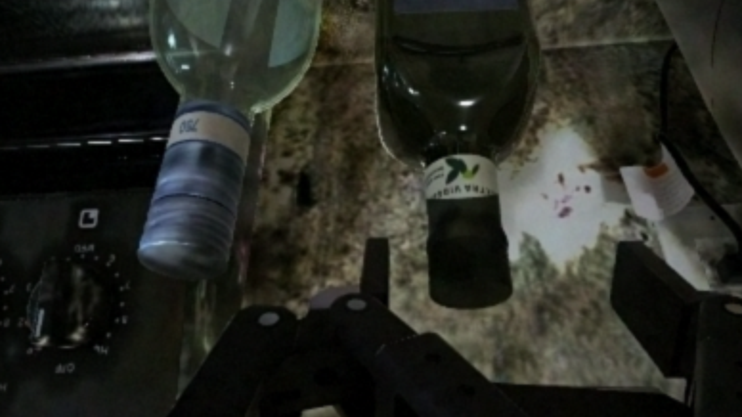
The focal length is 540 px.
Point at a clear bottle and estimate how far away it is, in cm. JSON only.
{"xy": [257, 12], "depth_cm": 21.5}
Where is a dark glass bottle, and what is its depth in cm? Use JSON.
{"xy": [442, 67], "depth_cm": 22.2}
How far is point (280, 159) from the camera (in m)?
0.47
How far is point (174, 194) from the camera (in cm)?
18.1
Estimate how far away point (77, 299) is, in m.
0.30
